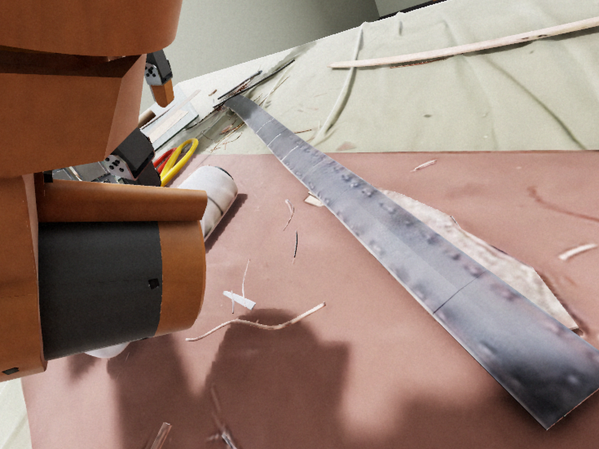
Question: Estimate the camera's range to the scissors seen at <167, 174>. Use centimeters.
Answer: about 39.0 centimetres

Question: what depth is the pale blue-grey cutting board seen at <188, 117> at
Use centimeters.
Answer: about 55.5 centimetres

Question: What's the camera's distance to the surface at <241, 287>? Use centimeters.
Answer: about 19.9 centimetres

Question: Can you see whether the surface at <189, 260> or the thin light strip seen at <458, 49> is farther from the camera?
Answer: the thin light strip seen at <458, 49>

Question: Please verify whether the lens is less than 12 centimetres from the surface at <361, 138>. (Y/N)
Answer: N

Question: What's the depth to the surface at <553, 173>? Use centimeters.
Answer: about 14.0 centimetres

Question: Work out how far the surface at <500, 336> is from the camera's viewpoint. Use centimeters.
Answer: about 10.2 centimetres

